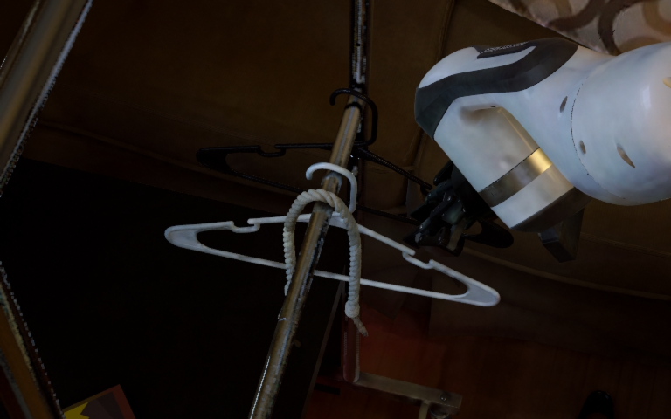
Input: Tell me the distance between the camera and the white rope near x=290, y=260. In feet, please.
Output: 5.1 feet
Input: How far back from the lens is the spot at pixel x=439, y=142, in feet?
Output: 4.0 feet
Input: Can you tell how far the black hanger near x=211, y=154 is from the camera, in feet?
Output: 5.6 feet
